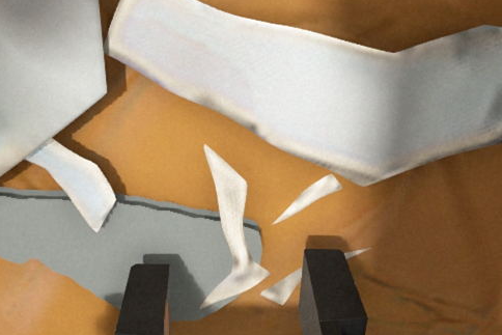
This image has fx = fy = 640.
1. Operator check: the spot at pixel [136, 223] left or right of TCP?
left
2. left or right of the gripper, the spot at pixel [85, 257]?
left
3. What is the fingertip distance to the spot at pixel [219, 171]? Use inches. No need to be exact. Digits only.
1
